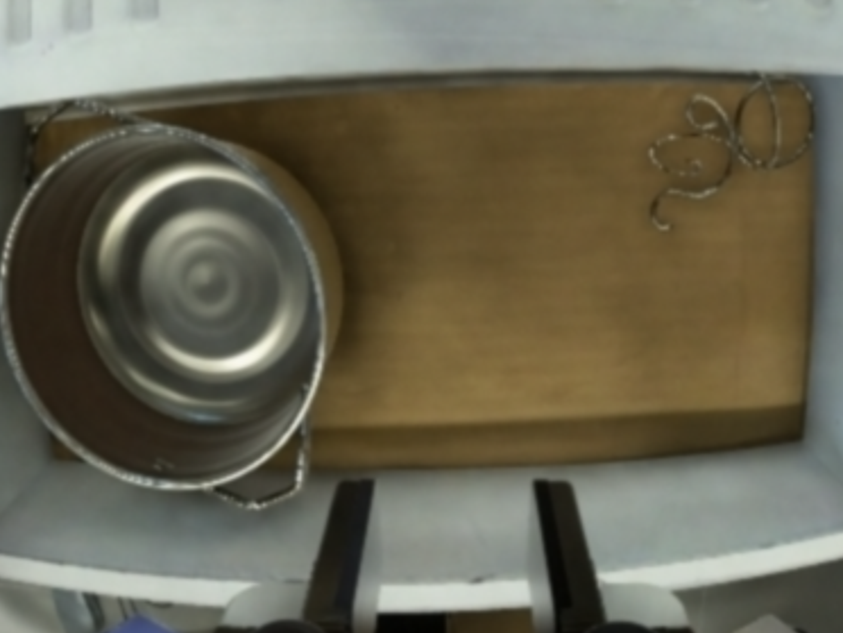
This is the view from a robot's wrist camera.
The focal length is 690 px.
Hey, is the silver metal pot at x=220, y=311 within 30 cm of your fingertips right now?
Yes.
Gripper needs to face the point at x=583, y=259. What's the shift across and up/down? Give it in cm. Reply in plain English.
Relative to where the gripper currently aims, the point at x=583, y=259 lies 4.8 cm to the right and 1.2 cm up.
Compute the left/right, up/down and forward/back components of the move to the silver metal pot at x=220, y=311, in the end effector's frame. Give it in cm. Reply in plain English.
In gripper coordinates, the offset from the fingertips to the silver metal pot at x=220, y=311 is 9.3 cm to the left, 1.1 cm down and 14.5 cm forward.
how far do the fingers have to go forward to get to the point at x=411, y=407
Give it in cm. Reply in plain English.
Counting only the direction the gripper points, the point at x=411, y=407 is ahead of the jaw tips by 13.6 cm.
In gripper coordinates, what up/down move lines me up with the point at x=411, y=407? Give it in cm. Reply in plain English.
The gripper's vertical error to the point at x=411, y=407, expressed in its own frame, is 4.6 cm down.
